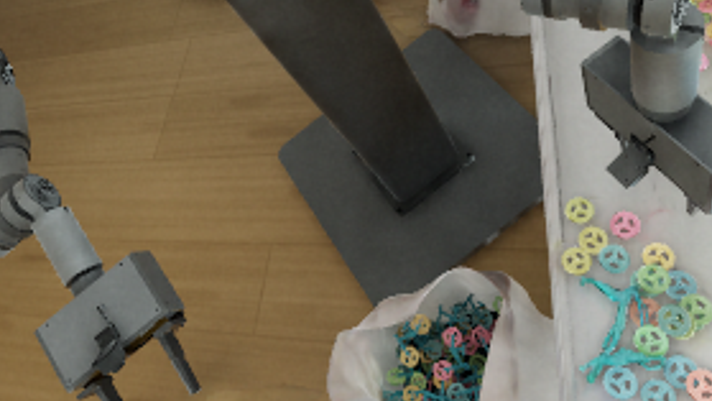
From the viewpoint, the spot at pixel column 136, row 95 is farther than the spot at pixel column 654, row 136 by approximately 1.2 m.
The camera sees the spot at pixel column 103, row 139 at a depth of 1.8 m.
Relative to the camera, the spot at pixel column 345, row 249 is deeper than the spot at pixel column 80, row 305 by 0.6 m.
The spot at pixel column 381, row 292 lies at roughly 1.3 m from the camera.
The spot at pixel column 363, row 121 lies at roughly 1.1 m from the camera.
